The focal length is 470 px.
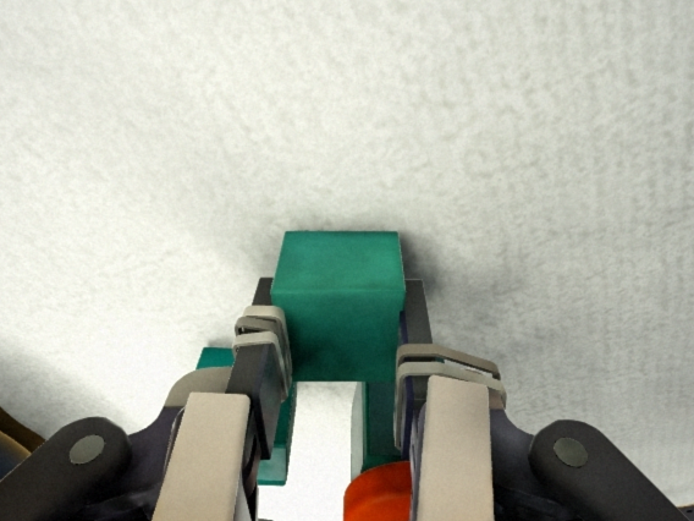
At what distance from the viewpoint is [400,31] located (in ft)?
0.321

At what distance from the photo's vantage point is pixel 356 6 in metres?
0.095

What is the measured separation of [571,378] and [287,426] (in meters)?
0.101

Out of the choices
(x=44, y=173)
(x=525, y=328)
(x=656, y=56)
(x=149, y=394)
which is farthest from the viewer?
(x=149, y=394)

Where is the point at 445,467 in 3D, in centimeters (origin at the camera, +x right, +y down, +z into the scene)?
(1.4, 2.9, 6.6)

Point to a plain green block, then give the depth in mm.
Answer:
(351,335), 114 mm

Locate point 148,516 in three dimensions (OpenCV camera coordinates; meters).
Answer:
(-0.034, 0.044, 0.084)

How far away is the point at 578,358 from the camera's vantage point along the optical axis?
16.0cm

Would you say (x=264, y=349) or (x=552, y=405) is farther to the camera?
(x=552, y=405)

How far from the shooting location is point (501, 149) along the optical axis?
0.373 feet

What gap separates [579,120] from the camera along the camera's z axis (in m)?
0.109

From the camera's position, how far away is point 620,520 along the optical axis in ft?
0.222

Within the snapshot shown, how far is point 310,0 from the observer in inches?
3.74

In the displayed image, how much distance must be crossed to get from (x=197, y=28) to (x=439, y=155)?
0.061 metres

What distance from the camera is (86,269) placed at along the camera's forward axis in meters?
0.139

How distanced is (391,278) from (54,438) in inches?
2.78

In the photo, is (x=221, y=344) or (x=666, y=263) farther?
(x=221, y=344)

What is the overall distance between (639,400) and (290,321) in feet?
0.465
